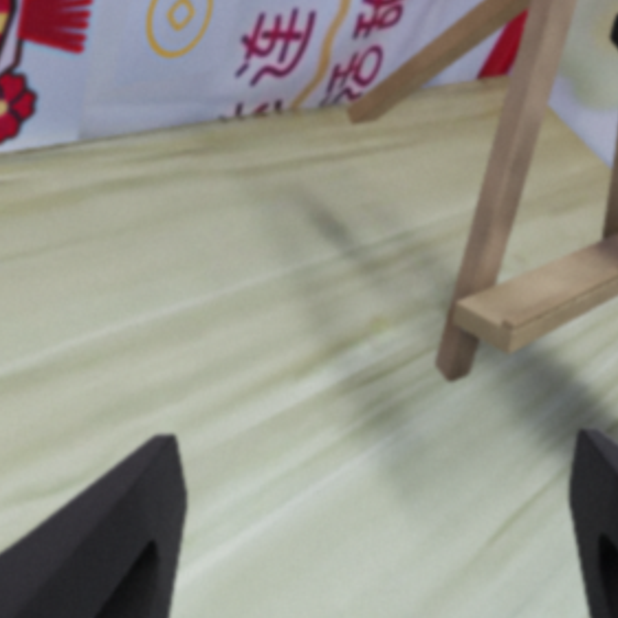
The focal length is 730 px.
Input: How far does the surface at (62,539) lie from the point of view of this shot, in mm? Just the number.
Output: 80
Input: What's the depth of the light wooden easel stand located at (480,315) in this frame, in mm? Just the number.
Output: 326
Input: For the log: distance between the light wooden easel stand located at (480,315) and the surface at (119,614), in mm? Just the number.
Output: 252
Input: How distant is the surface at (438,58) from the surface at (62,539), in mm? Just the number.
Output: 375
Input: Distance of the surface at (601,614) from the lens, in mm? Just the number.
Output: 96
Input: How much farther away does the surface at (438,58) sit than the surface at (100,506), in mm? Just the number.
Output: 314
